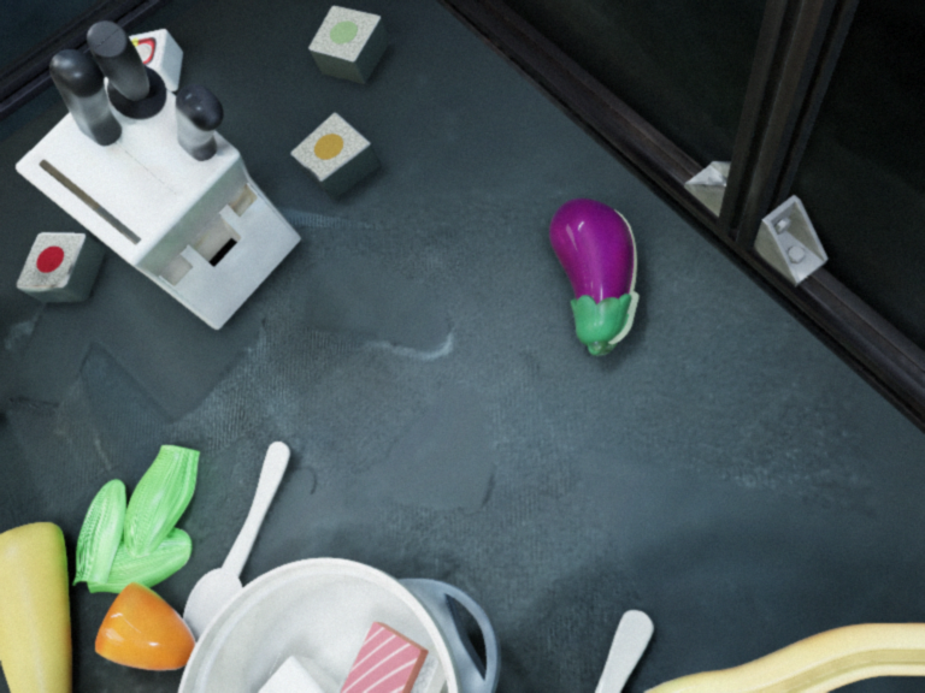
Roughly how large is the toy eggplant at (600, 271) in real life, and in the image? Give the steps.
True span ~ 7.4 cm
Edges: (580, 198), (620, 340)
Span in the image = sqrt((620 - 580)**2 + (340 - 198)**2) = 148 px
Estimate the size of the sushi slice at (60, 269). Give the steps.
True span ~ 4.8 cm
Edges: (47, 301), (77, 233)
Span in the image = sqrt((77 - 47)**2 + (301 - 233)**2) = 74 px
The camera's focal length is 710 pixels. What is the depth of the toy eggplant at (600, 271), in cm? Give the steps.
Depth = focal length * true span / span in the image = 710 * 7.4 / 148 = 35.5 cm
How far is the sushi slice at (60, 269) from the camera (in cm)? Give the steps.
Depth = focal length * true span / span in the image = 710 * 4.8 / 74 = 46.1 cm
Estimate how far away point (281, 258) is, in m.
0.42
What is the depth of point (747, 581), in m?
0.31
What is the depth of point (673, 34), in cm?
32.6
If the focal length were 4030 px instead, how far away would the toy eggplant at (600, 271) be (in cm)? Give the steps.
Depth = focal length * true span / span in the image = 4030 * 7.4 / 148 = 201.5 cm
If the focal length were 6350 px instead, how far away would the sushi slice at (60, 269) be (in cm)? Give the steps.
Depth = focal length * true span / span in the image = 6350 * 4.8 / 74 = 411.9 cm
